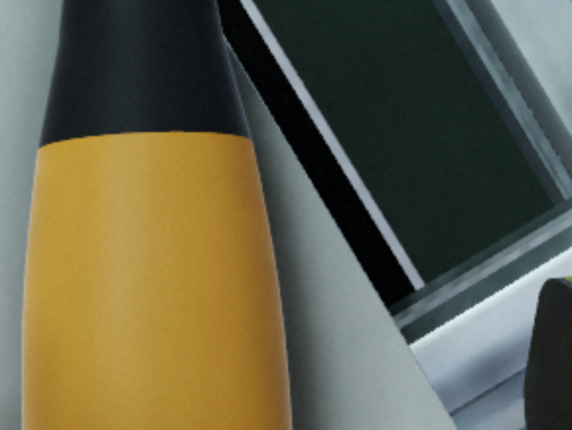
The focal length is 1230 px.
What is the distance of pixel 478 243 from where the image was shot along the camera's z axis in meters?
0.907

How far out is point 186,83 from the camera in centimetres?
11.1

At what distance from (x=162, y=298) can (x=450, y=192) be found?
0.809m

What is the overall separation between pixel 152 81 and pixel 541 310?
39 mm

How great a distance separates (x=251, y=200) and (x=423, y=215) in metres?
0.796

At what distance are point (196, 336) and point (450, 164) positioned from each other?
0.809 m

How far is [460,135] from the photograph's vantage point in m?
0.903

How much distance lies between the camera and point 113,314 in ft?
0.345

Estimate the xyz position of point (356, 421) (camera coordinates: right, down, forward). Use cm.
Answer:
(0.7, 2.2, 13.2)

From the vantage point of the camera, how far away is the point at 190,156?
0.109 m

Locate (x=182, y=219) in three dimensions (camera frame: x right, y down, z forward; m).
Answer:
(-0.009, 0.000, 0.107)

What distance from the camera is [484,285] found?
16.0cm

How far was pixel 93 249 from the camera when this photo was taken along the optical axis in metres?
0.107

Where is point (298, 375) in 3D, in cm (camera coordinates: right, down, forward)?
(0.1, 1.7, 13.2)

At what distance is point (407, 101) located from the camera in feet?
2.950

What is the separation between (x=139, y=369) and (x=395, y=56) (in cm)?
80.8

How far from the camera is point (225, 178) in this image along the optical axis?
11.1cm

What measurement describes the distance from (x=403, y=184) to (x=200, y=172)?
0.797 m
